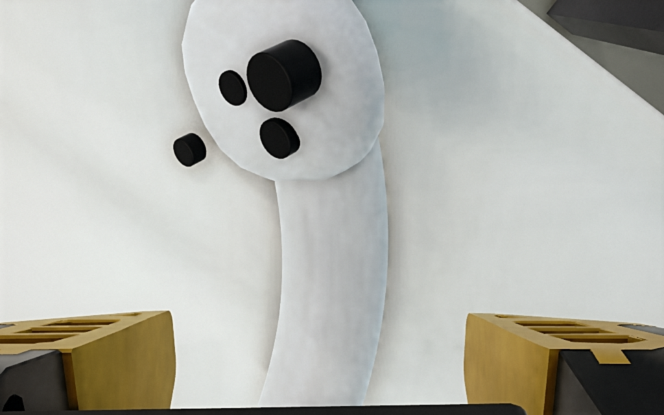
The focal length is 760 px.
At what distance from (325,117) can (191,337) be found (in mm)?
97

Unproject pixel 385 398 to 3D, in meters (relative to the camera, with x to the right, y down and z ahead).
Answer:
(0.017, 0.060, 0.236)

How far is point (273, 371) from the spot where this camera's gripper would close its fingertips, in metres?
0.061

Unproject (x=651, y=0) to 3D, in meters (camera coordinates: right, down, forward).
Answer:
(0.276, -0.179, 0.654)

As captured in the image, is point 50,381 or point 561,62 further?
point 561,62

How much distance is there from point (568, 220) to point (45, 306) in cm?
15.7

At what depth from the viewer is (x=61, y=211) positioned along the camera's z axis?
219mm

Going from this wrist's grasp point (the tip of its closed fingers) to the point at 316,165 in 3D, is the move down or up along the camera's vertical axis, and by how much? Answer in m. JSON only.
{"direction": "up", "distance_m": 0.038}

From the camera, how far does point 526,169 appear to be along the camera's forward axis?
0.215 metres

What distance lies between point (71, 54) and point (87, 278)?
0.065 meters

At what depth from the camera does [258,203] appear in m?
0.218

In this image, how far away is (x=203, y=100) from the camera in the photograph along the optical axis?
7.29 inches

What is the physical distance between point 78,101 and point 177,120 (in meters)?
0.028

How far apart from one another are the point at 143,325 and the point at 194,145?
0.077 m

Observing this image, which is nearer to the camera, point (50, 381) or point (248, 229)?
point (50, 381)

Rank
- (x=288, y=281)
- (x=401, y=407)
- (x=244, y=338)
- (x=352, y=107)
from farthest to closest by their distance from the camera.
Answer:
(x=244, y=338) > (x=288, y=281) > (x=352, y=107) > (x=401, y=407)

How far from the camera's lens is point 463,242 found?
221 mm

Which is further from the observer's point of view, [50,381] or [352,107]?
[352,107]

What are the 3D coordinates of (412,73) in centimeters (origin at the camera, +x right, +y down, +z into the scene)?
(2.2, -3.7, 20.7)

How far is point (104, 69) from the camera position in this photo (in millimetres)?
207

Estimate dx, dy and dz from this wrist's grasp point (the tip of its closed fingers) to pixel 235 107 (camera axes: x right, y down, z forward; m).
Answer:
(-0.020, -0.052, 0.023)

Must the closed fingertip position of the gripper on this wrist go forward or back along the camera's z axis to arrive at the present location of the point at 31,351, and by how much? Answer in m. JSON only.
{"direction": "back", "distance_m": 0.065}

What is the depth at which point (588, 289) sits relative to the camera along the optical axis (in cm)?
22.5

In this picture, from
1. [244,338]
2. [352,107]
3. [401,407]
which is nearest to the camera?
[401,407]

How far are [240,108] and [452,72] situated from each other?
0.210ft

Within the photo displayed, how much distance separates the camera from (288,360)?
20.4cm

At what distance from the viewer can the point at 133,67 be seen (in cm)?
20.7
